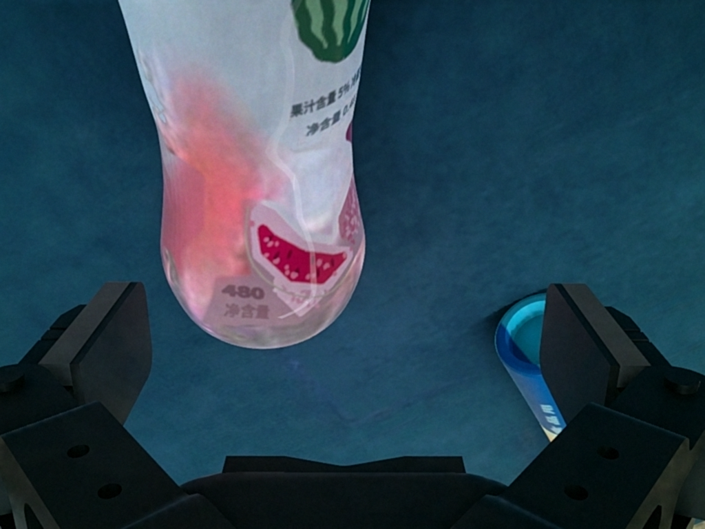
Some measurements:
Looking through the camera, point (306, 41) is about 162 mm away.
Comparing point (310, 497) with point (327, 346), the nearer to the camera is point (310, 497).
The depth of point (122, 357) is 132 mm.
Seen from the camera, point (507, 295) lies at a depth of 331 mm.
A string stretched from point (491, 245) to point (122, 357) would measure 205 mm.
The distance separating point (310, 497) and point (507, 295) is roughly 262 mm.
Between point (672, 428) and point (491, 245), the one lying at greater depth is point (491, 245).
